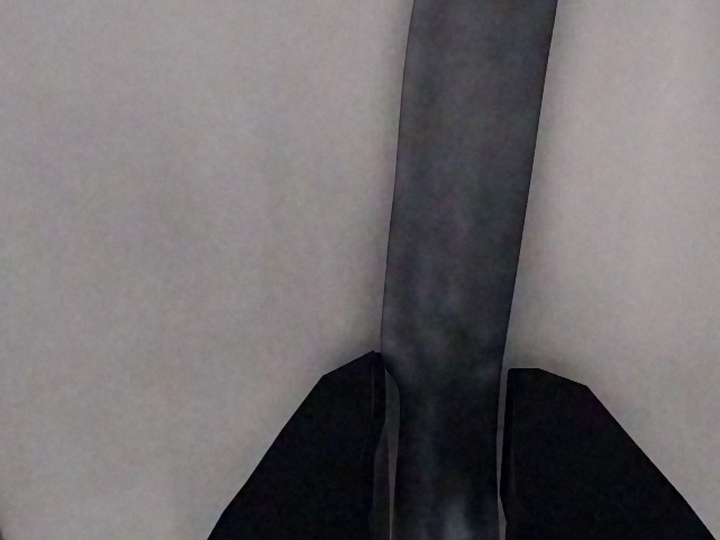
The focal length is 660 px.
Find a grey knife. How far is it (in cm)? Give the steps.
Position in the image: (461, 89)
Endpoints: (388, 233), (521, 246)
Apparent span = √((521 − 388)² + (246 − 233)²) = 134 px
True span ≈ 1.7 cm
Distance = focal length × true span / apparent span = 660 × 1.7 / 134 = 8.4 cm
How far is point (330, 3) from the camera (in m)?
0.091
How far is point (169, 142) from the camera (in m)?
0.098
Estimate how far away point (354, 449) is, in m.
0.072
